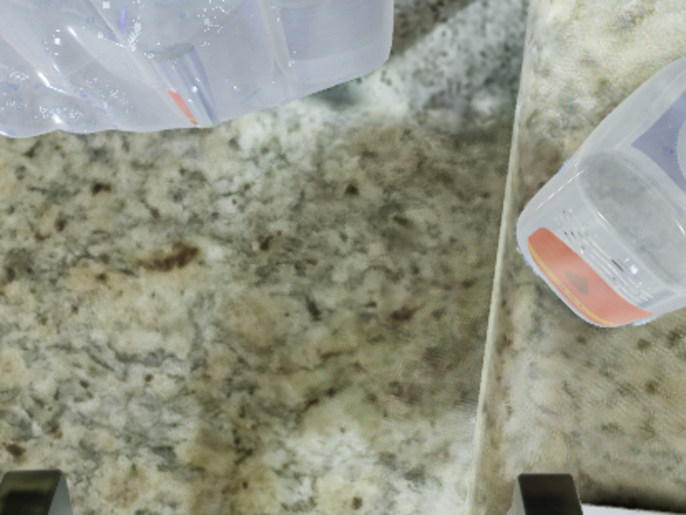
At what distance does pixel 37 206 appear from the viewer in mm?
557

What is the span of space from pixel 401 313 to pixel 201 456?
127mm

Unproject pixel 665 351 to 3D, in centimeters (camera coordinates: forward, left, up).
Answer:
(42.3, -13.0, -3.8)

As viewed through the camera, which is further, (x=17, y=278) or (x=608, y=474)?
(x=17, y=278)

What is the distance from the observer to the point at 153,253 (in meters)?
0.55

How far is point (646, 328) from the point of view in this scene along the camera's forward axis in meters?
0.42

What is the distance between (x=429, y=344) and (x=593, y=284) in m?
0.19

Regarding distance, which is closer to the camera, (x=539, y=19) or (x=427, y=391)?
(x=539, y=19)

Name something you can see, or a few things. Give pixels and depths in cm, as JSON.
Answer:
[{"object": "water bottle pack", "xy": [203, 95], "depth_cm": 49.8}]

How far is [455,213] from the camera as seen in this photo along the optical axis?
21.77 inches

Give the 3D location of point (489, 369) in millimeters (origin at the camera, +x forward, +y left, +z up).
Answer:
(437, -61, -47)

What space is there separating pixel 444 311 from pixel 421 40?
0.15m

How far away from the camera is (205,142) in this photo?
560 millimetres

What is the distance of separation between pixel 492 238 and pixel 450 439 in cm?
10.7

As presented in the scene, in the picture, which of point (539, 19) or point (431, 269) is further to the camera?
point (431, 269)

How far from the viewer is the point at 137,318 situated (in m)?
0.55

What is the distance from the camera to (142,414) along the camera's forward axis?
544mm

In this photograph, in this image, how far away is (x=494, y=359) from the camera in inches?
17.08
